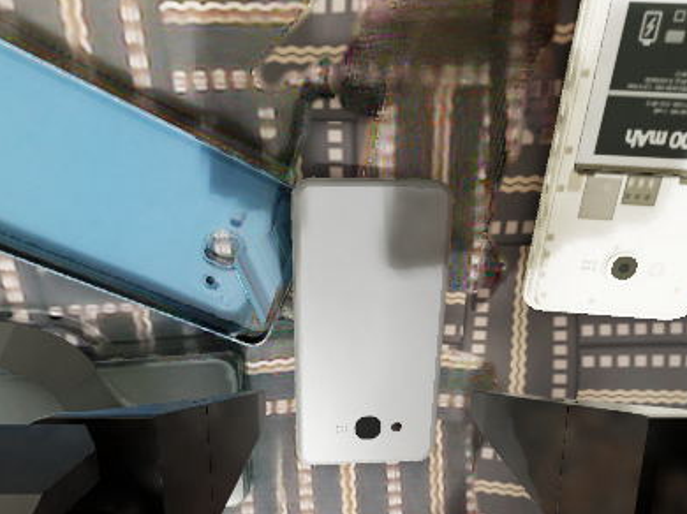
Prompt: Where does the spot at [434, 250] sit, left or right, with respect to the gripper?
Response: right

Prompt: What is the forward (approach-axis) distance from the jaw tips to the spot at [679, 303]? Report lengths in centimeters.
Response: 1.2

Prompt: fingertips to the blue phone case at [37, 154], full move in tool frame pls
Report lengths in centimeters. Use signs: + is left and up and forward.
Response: 13.7, 10.2, 1.1

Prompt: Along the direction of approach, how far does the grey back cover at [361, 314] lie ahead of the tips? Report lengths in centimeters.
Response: 2.2

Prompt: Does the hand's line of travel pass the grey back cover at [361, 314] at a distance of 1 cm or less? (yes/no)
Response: no

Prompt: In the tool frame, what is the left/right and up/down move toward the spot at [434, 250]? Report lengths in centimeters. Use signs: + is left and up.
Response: -3.2, 6.2

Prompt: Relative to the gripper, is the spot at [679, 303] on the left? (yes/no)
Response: no

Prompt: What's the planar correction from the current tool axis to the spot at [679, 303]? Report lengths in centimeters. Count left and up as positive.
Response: -13.9, 3.9

